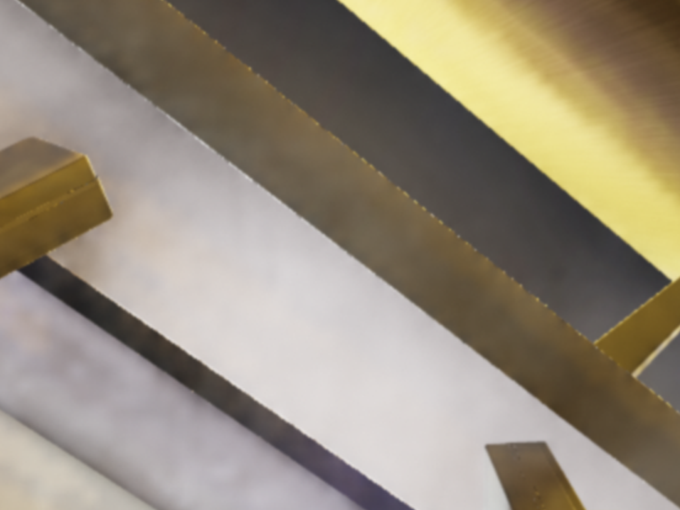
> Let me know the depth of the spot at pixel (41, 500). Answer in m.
0.401
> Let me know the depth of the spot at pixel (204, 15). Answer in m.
0.687
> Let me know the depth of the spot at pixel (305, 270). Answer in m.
0.192
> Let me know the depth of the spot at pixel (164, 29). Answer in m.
0.147
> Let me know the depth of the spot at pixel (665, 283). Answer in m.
0.729
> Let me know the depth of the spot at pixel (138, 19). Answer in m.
0.146
